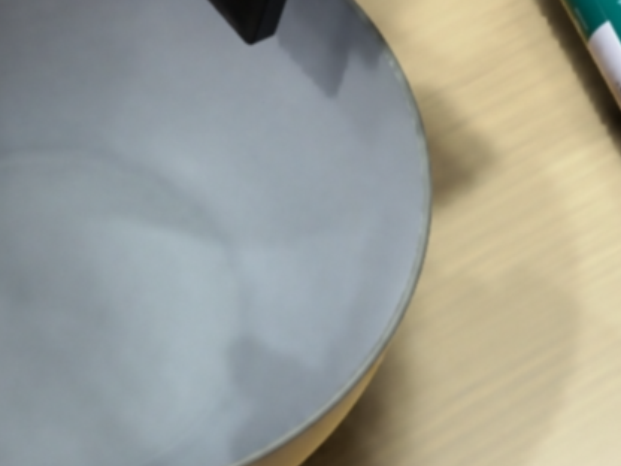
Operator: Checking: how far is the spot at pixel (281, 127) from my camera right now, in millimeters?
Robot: 807
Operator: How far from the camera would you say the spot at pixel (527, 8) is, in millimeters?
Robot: 857
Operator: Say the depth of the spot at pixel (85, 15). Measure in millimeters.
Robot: 814
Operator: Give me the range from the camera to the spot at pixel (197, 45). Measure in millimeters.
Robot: 812
